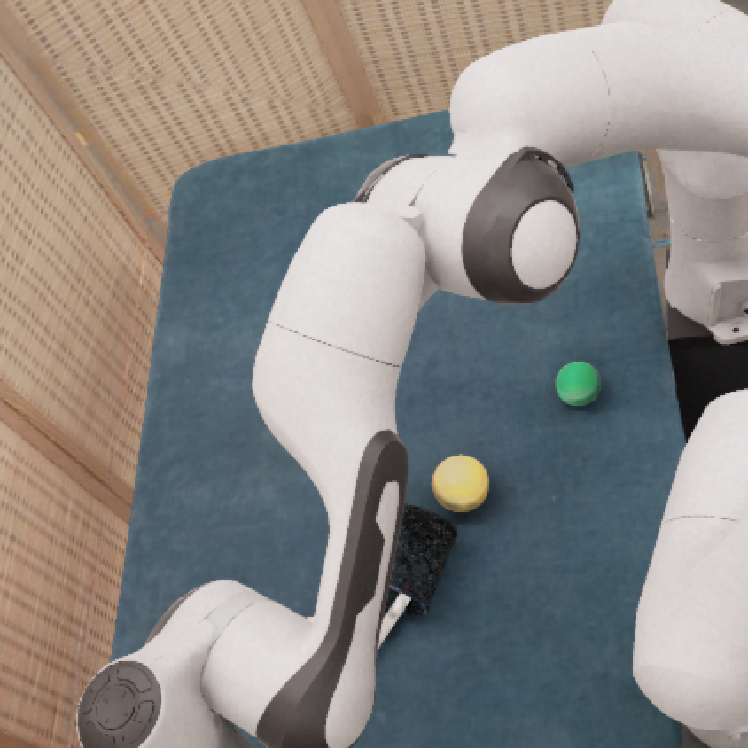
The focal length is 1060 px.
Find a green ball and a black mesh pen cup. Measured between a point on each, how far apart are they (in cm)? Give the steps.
Green ball: at (571, 383), depth ~ 123.0 cm
Black mesh pen cup: at (440, 527), depth ~ 116.1 cm
Gap in the image plane ~ 22.1 cm
Depth gap = 123.0 - 116.1 = 6.9 cm
Straight-line distance = sqrt(gap in the image plane**2 + depth gap**2) = sqrt(22.1**2 + 6.9**2) = 23.2 cm
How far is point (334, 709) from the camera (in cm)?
77.2
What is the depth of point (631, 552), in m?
1.160
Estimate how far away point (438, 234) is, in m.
0.819
